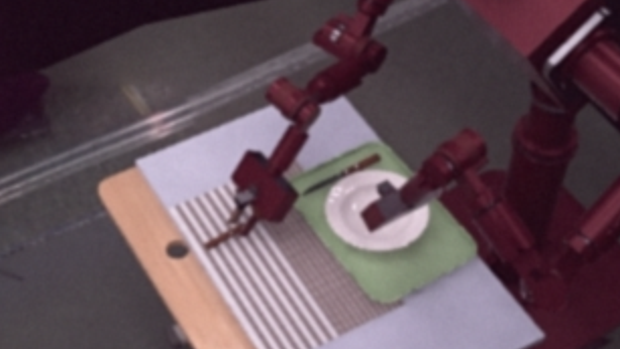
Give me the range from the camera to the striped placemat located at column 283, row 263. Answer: The striped placemat located at column 283, row 263 sits about 2.40 meters away.
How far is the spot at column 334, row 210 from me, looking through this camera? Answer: The depth is 2.45 meters.
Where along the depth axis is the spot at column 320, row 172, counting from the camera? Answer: Around 2.56 meters.
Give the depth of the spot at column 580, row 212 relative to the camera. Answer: 3.09 meters, roughly.
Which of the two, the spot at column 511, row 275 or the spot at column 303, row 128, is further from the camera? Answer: The spot at column 511, row 275, by depth.
